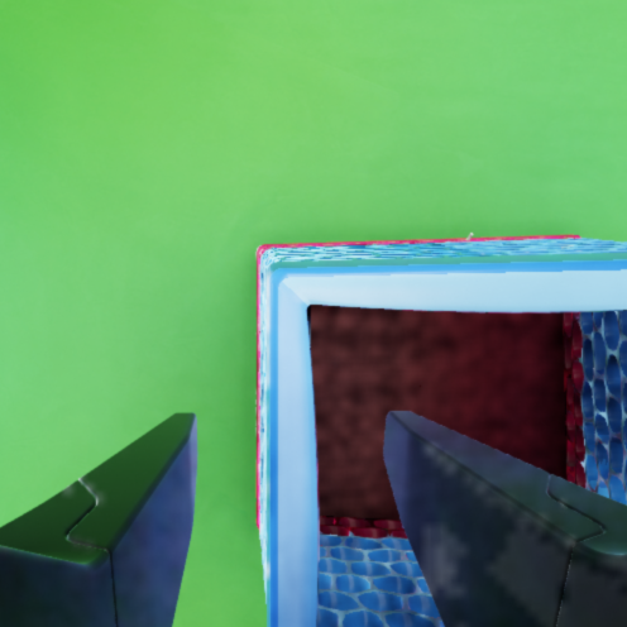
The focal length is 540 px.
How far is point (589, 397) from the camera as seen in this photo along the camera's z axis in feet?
0.688

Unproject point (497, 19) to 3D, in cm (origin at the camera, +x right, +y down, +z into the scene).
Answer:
(7.9, -12.9, 25.2)

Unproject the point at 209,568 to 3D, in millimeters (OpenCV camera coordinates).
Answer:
(-48, 116, 240)

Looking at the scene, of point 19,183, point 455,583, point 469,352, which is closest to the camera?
point 455,583

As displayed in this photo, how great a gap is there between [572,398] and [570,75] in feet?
0.451

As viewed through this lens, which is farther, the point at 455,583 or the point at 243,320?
the point at 243,320

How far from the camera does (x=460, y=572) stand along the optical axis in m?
0.079

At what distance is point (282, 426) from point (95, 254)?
0.633 feet

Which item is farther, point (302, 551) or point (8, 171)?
point (8, 171)

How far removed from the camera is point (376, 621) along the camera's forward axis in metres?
0.144

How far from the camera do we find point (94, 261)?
0.832 ft

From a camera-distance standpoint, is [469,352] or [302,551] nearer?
[302,551]

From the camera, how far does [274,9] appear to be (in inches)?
10.17

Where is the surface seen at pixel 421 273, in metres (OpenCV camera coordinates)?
(0.018, -0.007, 0.097)

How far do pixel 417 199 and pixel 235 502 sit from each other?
158mm

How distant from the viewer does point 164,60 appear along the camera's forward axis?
0.259m

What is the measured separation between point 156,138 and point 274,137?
0.058 m

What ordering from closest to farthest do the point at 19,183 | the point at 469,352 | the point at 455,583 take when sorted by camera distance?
1. the point at 455,583
2. the point at 469,352
3. the point at 19,183

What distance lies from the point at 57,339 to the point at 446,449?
0.725ft

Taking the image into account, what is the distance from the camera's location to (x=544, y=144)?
0.247 metres

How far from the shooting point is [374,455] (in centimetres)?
23.7

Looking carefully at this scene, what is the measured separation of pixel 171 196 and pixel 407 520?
0.662 feet

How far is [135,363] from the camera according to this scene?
0.817 feet
